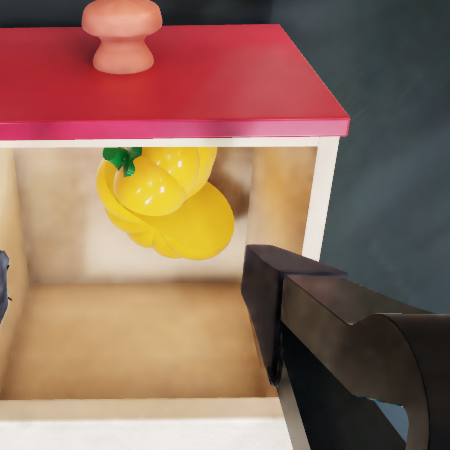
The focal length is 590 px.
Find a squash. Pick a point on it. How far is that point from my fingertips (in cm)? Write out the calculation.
Where the fingertips would meet: pixel (125, 277), depth: about 14.2 cm
Squash: pixel (161, 212), depth: about 19.9 cm
Forward = object depth - fingertip depth = 19.9 - 14.2 = 5.7 cm
Right of the fingertips: about 1.0 cm
Down from the fingertips: about -1.0 cm
Distance = sqrt(forward^2 + right^2 + down^2) = sqrt(5.7^2 + 1.0^2 + (-1.0)^2) = 5.9 cm
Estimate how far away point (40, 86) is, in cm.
17.0
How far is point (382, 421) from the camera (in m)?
0.103
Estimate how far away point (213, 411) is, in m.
0.191
